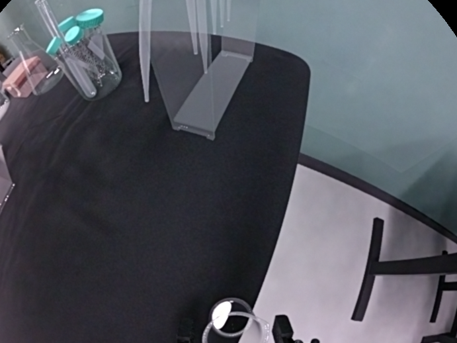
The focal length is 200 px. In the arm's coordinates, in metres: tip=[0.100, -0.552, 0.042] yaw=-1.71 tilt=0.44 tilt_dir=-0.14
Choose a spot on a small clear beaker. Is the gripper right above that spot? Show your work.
Small clear beaker: pixel (243, 334)
Spot straight below the gripper: (231, 315)
Offset right in the picture: about 0.009 m
Offset up in the picture: about -0.017 m
Picture right, in the arm's axes = (cos(yaw), sin(yaw)) = (cos(-1.71), sin(-1.71)) = (-0.139, -0.990)
Picture up, in the arm's axes = (-sin(yaw), cos(yaw)) = (0.990, -0.139)
Move = offset right * picture right + offset up * picture up = 0.009 * (-0.139, -0.990) + (-0.017) * (0.990, -0.139) = (-0.018, -0.007) m
Goal = tip + move = (0.100, -0.552) + (-0.018, -0.007) = (0.082, -0.559) m
Distance to move = sqrt((-0.018)^2 + (-0.007)^2) = 0.019 m
Lined up (within 0.02 m)? 0.019 < 0.02, so yes
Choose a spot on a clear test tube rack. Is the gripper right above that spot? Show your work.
Clear test tube rack: pixel (2, 184)
Spot straight below the gripper: (231, 315)
Offset right in the picture: about -0.315 m
Offset up in the picture: about 0.111 m
Picture right, in the arm's axes = (cos(yaw), sin(yaw)) = (cos(-1.71), sin(-1.71)) = (-0.139, -0.990)
Picture up, in the arm's axes = (-sin(yaw), cos(yaw)) = (0.990, -0.139)
Move = offset right * picture right + offset up * picture up = -0.315 * (-0.139, -0.990) + 0.111 * (0.990, -0.139) = (0.154, 0.296) m
Goal = tip + move = (0.100, -0.552) + (0.154, 0.296) = (0.254, -0.256) m
Distance to move = sqrt(0.154^2 + 0.296^2) = 0.334 m
Lined up (within 0.02 m)? 0.334 >= 0.02, so no
